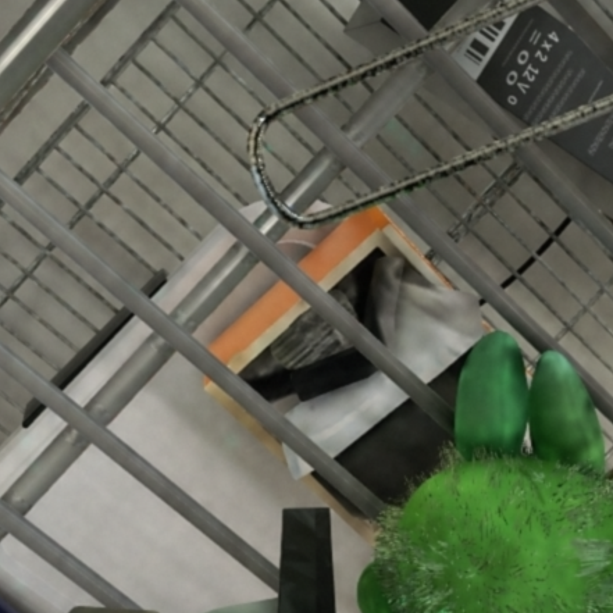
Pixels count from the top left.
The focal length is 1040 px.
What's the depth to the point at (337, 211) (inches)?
Depth: 5.4 in.

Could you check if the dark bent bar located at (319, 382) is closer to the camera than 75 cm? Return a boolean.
True

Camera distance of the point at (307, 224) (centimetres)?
Depth: 13.7 cm.

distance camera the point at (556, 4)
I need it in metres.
About 0.164 m.

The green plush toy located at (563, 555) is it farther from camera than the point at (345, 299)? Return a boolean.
False

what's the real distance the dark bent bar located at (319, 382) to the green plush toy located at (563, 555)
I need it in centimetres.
It's about 37.9 cm.

